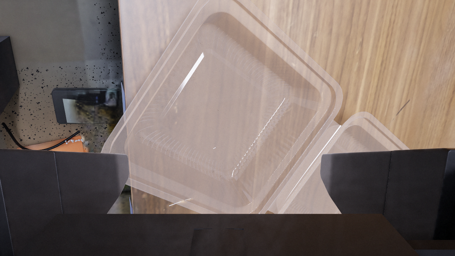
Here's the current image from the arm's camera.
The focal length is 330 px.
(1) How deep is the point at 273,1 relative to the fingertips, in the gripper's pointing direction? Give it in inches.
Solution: 5.0
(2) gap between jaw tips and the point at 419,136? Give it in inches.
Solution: 12.5
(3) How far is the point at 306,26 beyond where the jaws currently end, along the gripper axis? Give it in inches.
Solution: 5.6
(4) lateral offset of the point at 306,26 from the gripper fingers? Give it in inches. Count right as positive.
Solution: 2.6
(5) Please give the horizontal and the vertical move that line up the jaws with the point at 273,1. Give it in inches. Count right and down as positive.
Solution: [1.4, -3.3]
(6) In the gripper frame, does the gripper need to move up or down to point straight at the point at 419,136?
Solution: down
